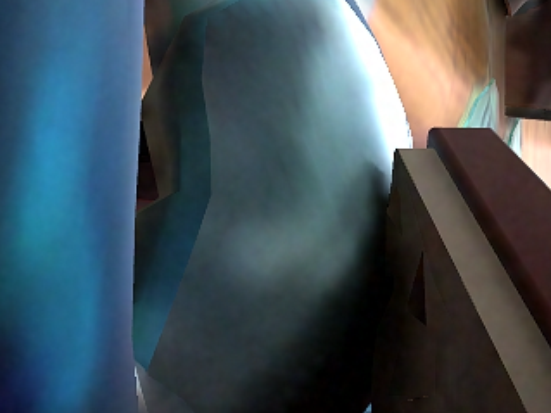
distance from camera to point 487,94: 18.7 inches
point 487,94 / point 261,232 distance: 16.7 inches
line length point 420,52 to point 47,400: 12.3 inches
